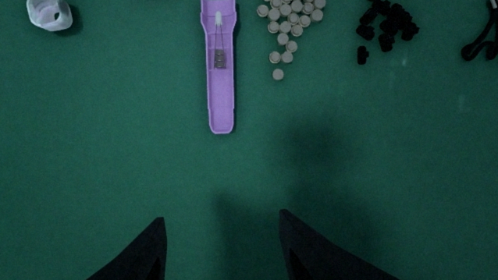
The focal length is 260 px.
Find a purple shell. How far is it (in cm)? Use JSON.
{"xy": [218, 58], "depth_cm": 16.8}
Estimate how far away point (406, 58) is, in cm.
17.9
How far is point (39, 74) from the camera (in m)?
0.178
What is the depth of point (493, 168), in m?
0.182
